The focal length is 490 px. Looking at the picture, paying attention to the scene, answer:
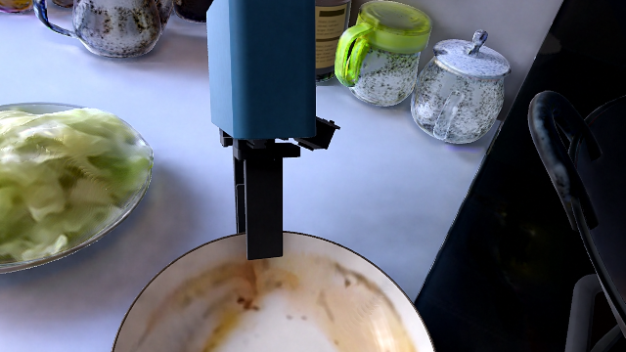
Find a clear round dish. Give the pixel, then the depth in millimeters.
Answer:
(123,215), 346 millimeters

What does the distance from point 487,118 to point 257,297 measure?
0.319 meters

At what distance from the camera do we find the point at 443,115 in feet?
1.607

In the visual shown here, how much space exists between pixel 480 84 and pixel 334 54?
17.8cm

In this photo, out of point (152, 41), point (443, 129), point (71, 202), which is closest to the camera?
point (71, 202)

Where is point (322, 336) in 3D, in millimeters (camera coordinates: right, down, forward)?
(6, 109, 330)

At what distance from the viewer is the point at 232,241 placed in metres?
0.340

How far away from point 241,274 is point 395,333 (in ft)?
0.372

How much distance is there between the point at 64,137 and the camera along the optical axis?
351mm

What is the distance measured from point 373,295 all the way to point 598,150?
0.166 m

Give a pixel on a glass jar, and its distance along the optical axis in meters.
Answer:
(444,104), 0.509 meters

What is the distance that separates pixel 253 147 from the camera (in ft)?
0.858

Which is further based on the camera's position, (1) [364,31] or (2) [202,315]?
(1) [364,31]

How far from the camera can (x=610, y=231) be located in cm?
27.0

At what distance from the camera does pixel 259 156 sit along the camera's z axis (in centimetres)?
28.5

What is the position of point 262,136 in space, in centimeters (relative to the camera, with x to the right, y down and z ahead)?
(-2.7, -2.1, 26.0)

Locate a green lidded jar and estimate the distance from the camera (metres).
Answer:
[388,44], 0.521 metres

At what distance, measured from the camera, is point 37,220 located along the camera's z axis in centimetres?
31.5

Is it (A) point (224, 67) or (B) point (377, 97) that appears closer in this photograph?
(A) point (224, 67)

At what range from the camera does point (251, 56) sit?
25.1cm
